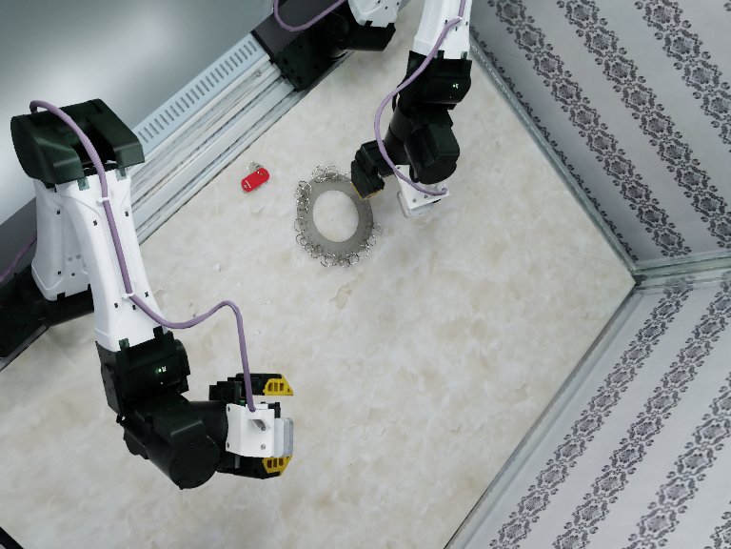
Am I right that the spot at (575, 294) is closer to the camera than the spot at (332, 45), or not? Format: JSON
Answer: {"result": false}
Is the red key tag near (260, 178) in excess of 3.1 feet from the lens? Format: JSON
Answer: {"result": true}
What is the depth value of the grey ring near (310, 190) (feet)? Format: JSON
Answer: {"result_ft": 4.9}
How far do you reckon the spot at (485, 237) is from the spot at (575, 294) (feet)? Format: JSON
Answer: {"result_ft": 0.7}
How much deeper does the spot at (725, 341) sit in the image than the spot at (443, 110) (feet)? Format: JSON
Answer: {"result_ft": 0.9}
how far is the grey ring near (310, 190) from the spot at (613, 233) in real life
In feet, please. Format: JSON
Answer: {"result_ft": 2.4}
Estimate how far from the lens the spot at (485, 237) is. In feet, please. Format: JSON
Answer: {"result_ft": 5.5}
Give me the depth of the spot at (613, 233). In feet, please. Format: JSON
Answer: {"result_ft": 6.3}
